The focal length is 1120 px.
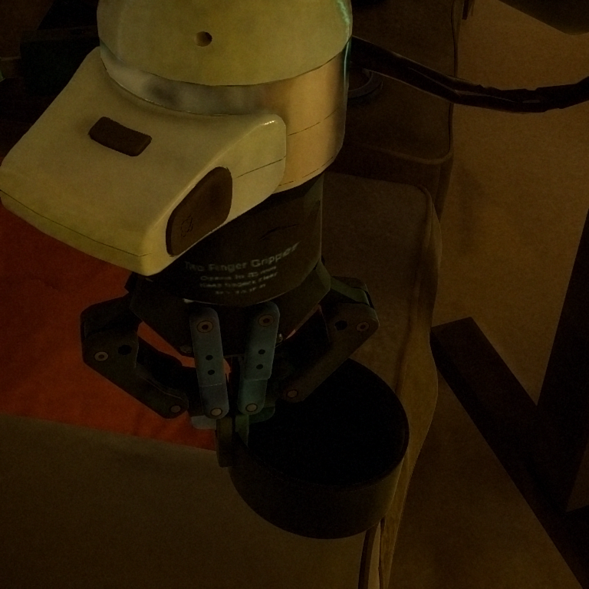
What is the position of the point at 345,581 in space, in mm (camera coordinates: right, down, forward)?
(29, 164, 638)

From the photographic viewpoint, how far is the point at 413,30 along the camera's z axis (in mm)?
1524

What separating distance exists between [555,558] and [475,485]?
14.4 cm

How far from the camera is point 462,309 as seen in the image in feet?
5.754

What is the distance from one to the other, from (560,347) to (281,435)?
74.0cm

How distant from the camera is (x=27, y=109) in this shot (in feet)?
4.554

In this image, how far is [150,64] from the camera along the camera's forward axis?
1.168 ft

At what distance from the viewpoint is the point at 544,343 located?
67.09 inches

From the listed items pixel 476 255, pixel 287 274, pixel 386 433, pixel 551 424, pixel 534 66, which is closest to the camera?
pixel 287 274

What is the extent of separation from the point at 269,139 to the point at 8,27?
1.097m

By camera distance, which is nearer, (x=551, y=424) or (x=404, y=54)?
(x=551, y=424)

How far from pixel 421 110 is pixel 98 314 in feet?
3.194

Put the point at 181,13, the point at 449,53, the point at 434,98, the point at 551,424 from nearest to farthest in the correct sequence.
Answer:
the point at 181,13, the point at 551,424, the point at 434,98, the point at 449,53

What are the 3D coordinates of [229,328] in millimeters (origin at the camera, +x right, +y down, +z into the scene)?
(-27, 14, 470)

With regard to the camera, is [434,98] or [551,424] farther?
[434,98]

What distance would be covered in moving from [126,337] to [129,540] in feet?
0.703

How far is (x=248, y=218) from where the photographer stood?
1.307ft

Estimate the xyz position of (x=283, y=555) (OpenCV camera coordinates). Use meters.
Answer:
(-0.006, 0.148, 0.635)

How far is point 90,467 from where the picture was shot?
68.7 cm

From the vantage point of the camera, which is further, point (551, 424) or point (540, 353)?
point (540, 353)

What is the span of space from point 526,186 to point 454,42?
51.6cm

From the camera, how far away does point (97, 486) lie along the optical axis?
670 mm

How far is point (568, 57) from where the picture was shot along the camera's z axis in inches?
91.28
